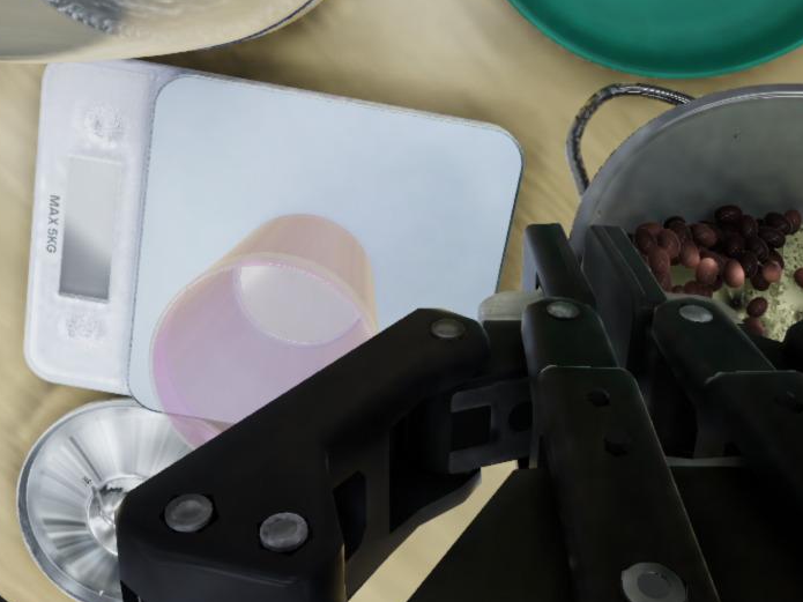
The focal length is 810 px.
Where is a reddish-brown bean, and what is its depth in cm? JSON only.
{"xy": [731, 229], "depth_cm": 21.8}
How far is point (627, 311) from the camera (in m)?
0.137
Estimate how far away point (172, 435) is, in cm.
38.4
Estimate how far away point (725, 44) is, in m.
0.331
